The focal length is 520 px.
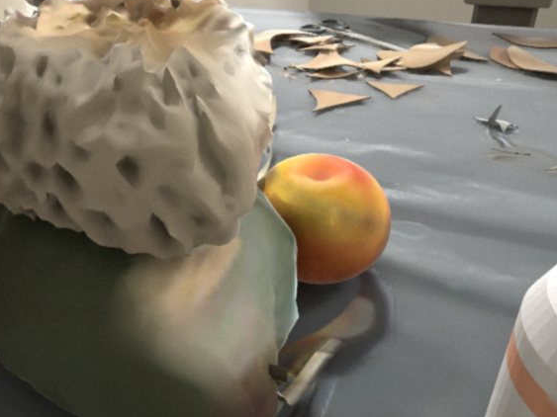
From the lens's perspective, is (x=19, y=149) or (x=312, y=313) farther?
(x=312, y=313)

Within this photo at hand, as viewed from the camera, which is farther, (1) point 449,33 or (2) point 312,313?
(1) point 449,33

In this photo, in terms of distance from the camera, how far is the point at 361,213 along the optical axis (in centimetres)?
25.1

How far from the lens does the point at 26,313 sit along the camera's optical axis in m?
0.189

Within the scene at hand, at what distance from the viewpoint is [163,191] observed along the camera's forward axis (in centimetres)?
16.5

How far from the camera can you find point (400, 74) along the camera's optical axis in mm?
552

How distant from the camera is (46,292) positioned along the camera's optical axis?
18.9 cm

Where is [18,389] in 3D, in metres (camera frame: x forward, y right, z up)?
(0.230, -0.119, -0.083)

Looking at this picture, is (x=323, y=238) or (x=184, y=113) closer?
(x=184, y=113)

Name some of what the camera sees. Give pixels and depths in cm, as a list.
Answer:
- tan triangle offcut [392,90]: 51.0 cm
- metal scissors [322,28]: 68.0 cm

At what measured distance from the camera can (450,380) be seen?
9.31 inches

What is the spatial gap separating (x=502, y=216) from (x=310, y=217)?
0.518ft

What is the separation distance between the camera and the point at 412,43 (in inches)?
25.03

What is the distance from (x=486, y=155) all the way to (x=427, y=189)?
2.80 inches

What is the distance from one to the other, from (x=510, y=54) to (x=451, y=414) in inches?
18.12

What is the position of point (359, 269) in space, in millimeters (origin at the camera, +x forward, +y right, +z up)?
(265, 40, -30)

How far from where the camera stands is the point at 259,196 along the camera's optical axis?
0.761ft
